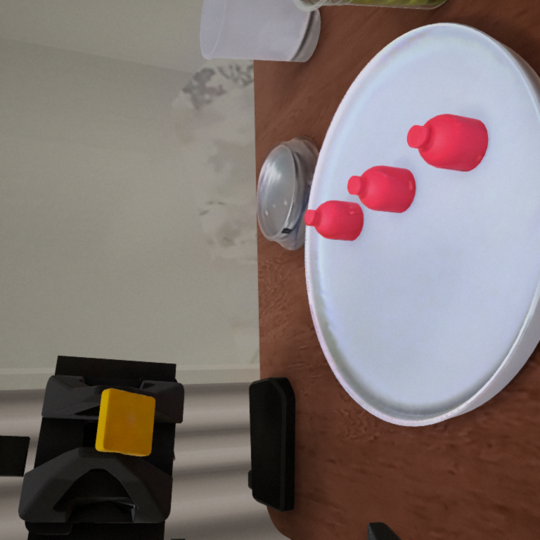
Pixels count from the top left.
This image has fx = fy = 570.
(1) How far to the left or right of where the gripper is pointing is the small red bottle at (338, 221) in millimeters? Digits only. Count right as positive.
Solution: +52
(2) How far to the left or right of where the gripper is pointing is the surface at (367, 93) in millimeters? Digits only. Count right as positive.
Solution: +75
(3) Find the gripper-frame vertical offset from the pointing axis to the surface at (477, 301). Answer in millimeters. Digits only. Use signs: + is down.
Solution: +27
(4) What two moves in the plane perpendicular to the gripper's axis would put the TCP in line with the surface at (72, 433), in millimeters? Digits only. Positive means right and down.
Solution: (-95, +82)
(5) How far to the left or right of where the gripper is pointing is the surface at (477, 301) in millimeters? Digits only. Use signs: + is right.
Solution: +111
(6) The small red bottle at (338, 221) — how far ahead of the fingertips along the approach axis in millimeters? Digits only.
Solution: 301
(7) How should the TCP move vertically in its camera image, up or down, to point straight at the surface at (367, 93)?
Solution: up
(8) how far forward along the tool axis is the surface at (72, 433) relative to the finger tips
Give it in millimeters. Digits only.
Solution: 160
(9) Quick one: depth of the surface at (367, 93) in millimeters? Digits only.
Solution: 405
